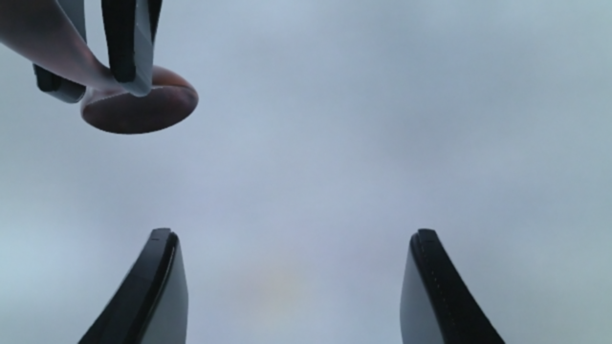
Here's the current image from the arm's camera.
**Question:** camera to point (x=334, y=283) distance pls
**Answer:** 69.4cm

**Question:** Say how far point (x=241, y=22) is from point (x=411, y=279).
**Answer:** 77.1cm

**Question:** At what distance from the camera does point (x=241, y=22) appear?
**Answer:** 85.9cm

**Question:** How much distance separates the camera from point (x=603, y=341)?
**Answer:** 64.5cm

**Question:** is the camera less than 28cm away from point (x=498, y=320)
**Answer:** no

**Question:** what is distance of point (x=411, y=279) to the camera
**Answer:** 12.5cm

**Question:** What's the distance from my viewpoint to point (x=333, y=61)?
**Answer:** 81.9cm

